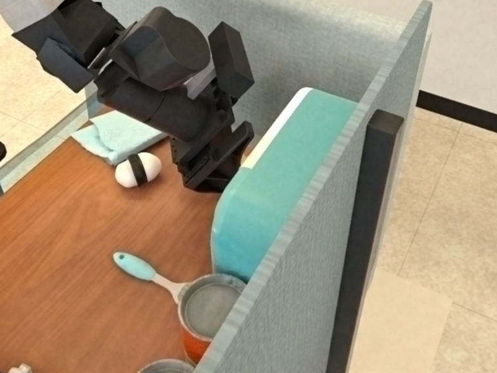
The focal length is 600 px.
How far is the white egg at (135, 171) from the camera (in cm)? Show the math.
True size ≈ 5.0 cm
Edge pixels: (122, 185), (152, 155)
Size in pixels = √((152 - 122)² + (185 - 155)²) = 42 px
Distance = focal length · true size / size in pixels = 600 · 5.0 / 42 = 71.4 cm
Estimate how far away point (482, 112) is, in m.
0.820
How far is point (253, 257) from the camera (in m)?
0.525
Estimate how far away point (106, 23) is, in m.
0.592
